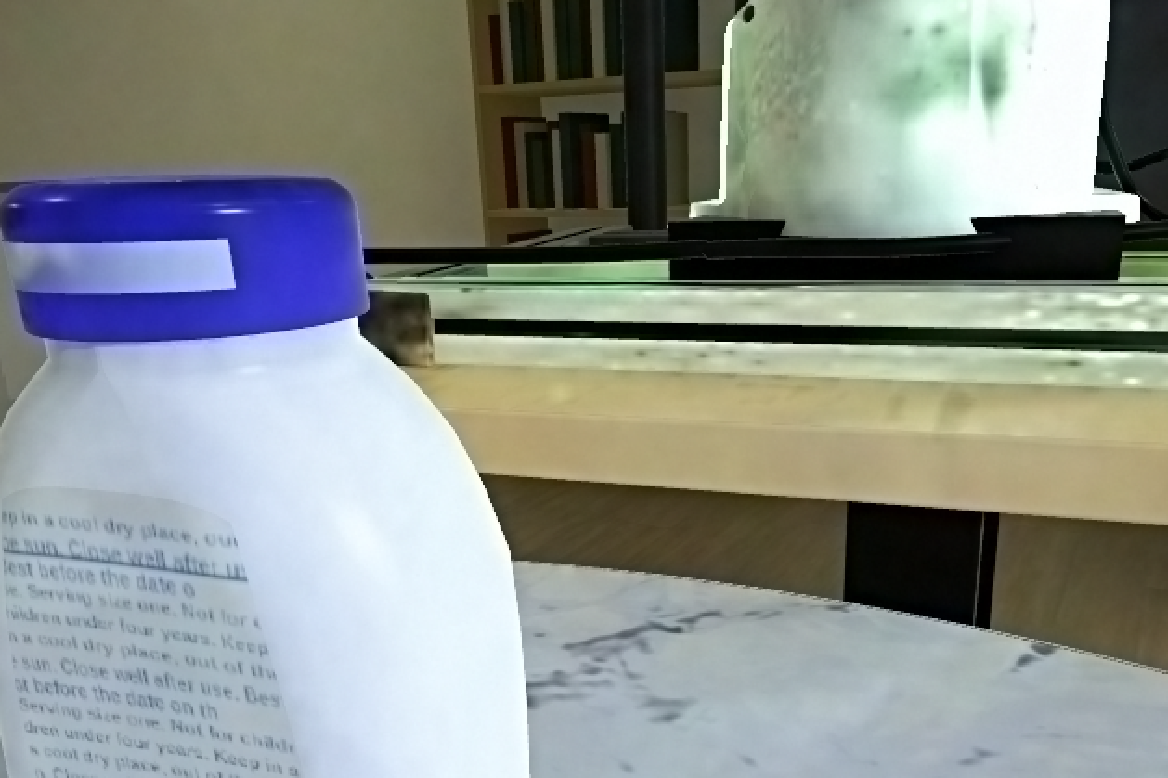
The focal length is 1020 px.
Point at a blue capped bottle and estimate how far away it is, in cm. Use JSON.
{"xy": [242, 533], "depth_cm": 11.3}
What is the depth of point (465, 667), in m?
0.128
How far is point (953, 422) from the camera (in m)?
0.325
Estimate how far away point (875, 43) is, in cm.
36.7
